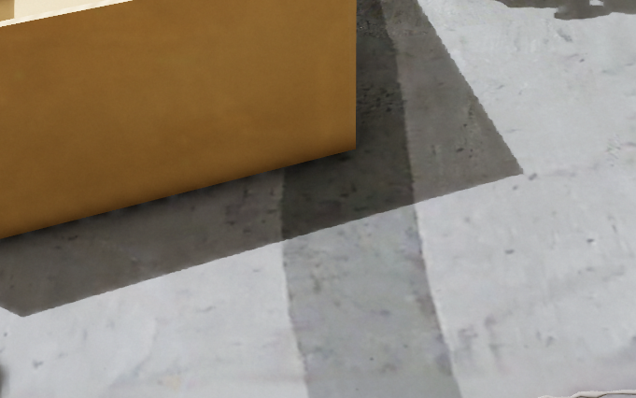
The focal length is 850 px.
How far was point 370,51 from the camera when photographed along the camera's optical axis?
1.494 feet

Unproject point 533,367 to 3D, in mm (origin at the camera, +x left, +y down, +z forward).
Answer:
(-81, 63, 335)

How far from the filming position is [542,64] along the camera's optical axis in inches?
17.30

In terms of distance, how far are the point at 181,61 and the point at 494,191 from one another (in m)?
0.152

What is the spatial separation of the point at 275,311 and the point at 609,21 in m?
0.243

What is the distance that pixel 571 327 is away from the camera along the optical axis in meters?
0.345

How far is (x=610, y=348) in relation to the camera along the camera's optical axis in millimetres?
338

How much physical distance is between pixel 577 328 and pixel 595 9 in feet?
0.652

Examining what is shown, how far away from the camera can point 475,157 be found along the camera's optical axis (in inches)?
15.87

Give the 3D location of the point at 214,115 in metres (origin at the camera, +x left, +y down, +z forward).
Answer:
(0.045, -0.036, 0.367)

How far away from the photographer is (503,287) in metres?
0.358

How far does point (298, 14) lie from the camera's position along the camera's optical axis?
337 millimetres

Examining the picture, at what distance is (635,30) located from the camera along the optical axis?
0.450m

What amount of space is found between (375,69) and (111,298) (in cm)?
18.1

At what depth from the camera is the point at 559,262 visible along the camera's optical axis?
1.194 feet

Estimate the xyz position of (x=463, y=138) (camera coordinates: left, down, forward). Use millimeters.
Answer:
(-69, -29, 411)

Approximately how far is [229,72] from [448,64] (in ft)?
0.464
